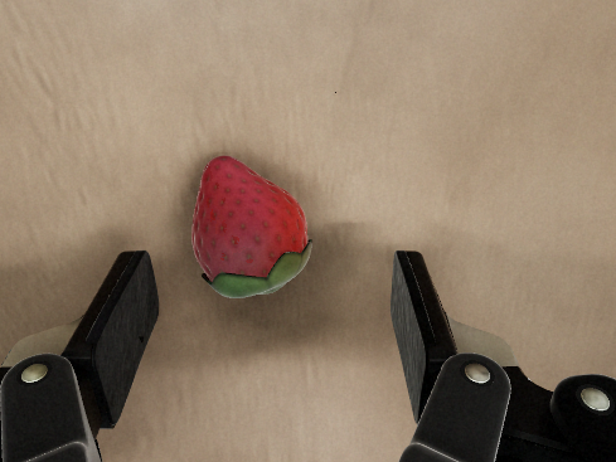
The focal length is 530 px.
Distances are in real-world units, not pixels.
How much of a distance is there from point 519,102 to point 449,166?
25 millimetres

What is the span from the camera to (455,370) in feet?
0.309

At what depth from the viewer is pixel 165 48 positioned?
0.409ft

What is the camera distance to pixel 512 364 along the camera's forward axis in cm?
10.3

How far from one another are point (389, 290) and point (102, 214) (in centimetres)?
8.9

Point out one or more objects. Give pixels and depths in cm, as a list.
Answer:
- strawberry (229, 239): 12.8 cm

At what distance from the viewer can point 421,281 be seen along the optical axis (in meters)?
0.121

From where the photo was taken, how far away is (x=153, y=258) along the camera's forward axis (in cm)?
16.2

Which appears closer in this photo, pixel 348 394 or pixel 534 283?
pixel 534 283

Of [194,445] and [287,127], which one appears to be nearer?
[287,127]

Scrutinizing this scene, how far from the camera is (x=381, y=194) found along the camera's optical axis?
0.496ft

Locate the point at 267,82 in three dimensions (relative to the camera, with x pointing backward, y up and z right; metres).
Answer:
(-0.133, 0.038, -0.010)

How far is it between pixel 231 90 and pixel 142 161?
0.108 feet

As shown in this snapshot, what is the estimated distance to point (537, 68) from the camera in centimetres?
11.8

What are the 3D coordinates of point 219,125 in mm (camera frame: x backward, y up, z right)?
(-141, 29, -24)

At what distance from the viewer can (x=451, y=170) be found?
5.56 inches

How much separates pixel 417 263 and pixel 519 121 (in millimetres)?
43

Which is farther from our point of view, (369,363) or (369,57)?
(369,363)
